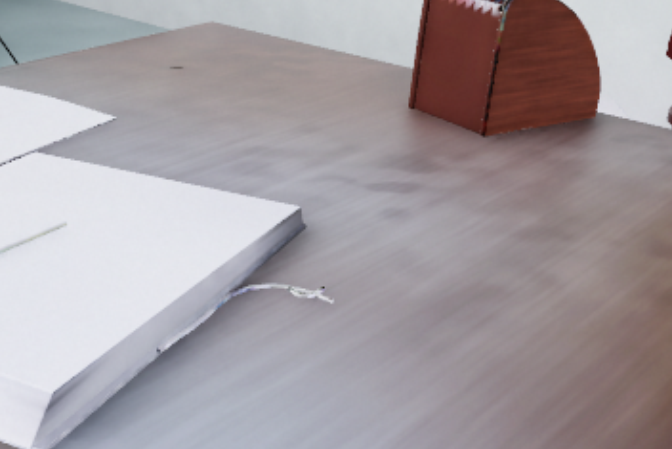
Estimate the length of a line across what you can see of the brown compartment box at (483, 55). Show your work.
Actual size ≈ 18.0 cm
Opposite edges: (416, 44), (601, 75)
Apparent size = √((601 - 416)² + (75 - 44)²) = 188 px
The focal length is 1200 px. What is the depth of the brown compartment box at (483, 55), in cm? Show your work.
Depth = focal length · actual size / apparent size = 1200 · 18.0 / 188 = 114.9 cm
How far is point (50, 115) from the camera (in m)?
1.053
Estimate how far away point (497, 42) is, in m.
1.044
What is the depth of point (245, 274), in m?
0.775
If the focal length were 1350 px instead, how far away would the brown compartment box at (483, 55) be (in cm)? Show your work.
Depth = focal length · actual size / apparent size = 1350 · 18.0 / 188 = 129.3 cm
